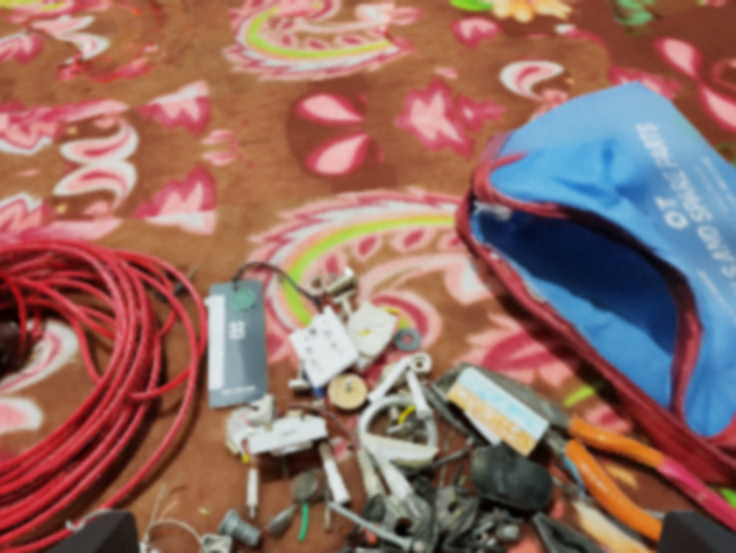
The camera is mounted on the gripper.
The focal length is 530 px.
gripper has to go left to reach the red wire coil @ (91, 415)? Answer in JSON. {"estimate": true}
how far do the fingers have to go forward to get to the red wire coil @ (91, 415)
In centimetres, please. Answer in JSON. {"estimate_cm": 25.3}
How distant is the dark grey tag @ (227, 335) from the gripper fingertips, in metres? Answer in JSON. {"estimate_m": 0.346}
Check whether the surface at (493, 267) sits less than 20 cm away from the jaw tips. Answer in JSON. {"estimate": false}
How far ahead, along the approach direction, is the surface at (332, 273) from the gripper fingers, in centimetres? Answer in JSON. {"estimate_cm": 35.8}
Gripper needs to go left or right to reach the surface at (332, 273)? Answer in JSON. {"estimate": "left"}
